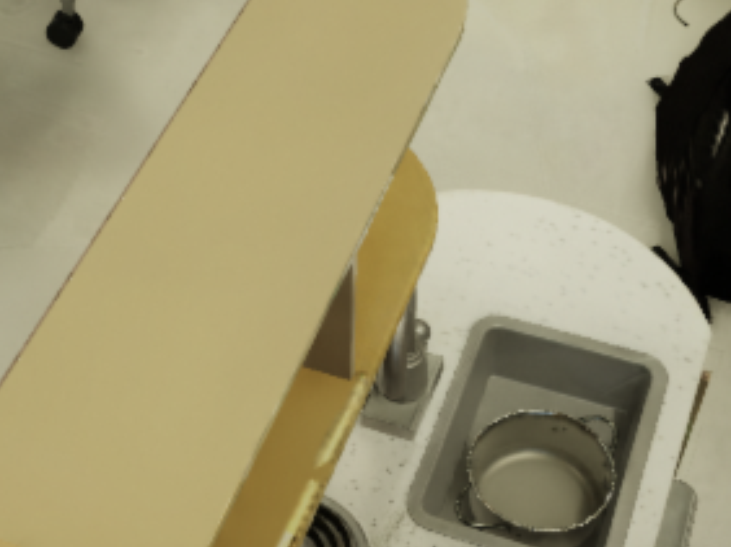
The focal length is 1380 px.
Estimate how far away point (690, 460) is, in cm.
187.9
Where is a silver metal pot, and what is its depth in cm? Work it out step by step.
Position in the image: (561, 475)
Edge pixels: (469, 454), (611, 493)
Size in pixels = √((611 − 469)² + (493 − 454)²) = 147 px
True size ≈ 12.9 cm
Distance = focal length × true size / size in pixels = 1380 × 12.9 / 147 = 121.1 cm
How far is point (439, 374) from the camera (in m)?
1.28
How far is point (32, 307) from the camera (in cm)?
213.5
